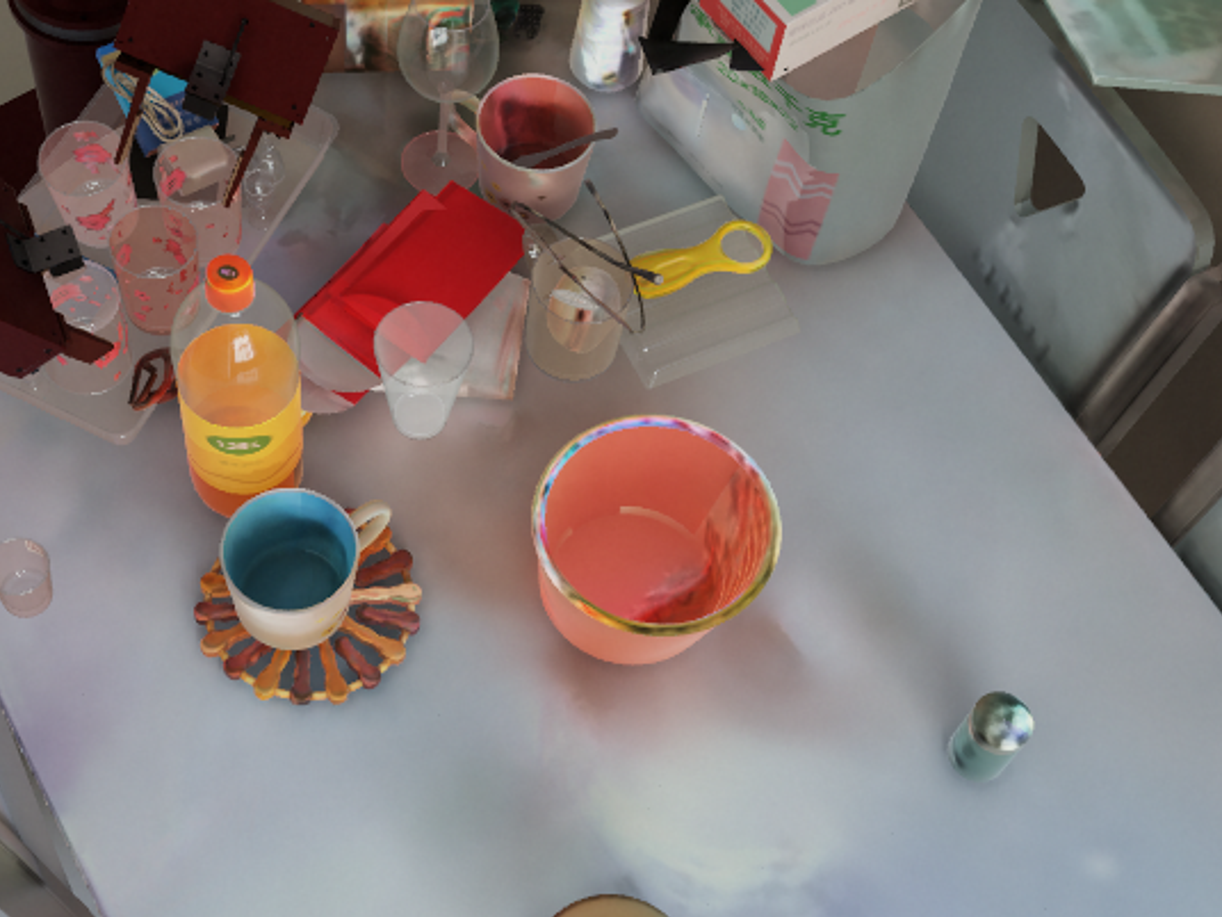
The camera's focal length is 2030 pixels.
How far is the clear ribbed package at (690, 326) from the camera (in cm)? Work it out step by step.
Actual size ≈ 13.9 cm
Opposite edges: (624, 351), (782, 292)
Apparent size = √((782 − 624)² + (351 − 292)²) = 169 px
Distance = focal length × actual size / apparent size = 2030 × 13.9 / 169 = 167.0 cm
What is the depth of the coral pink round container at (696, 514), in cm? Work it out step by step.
Actual size ≈ 18.2 cm
Opposite edges: (542, 601), (753, 460)
Apparent size = √((753 − 542)² + (601 − 460)²) = 254 px
Distance = focal length × actual size / apparent size = 2030 × 18.2 / 254 = 145.5 cm
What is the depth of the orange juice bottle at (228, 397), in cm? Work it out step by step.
Actual size ≈ 8.3 cm
Opposite edges: (180, 399), (300, 396)
Apparent size = √((300 − 180)² + (399 − 396)²) = 120 px
Distance = focal length × actual size / apparent size = 2030 × 8.3 / 120 = 140.4 cm
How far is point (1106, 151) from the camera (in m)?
1.563
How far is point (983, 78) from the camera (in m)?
1.650
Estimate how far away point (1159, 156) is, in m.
1.530
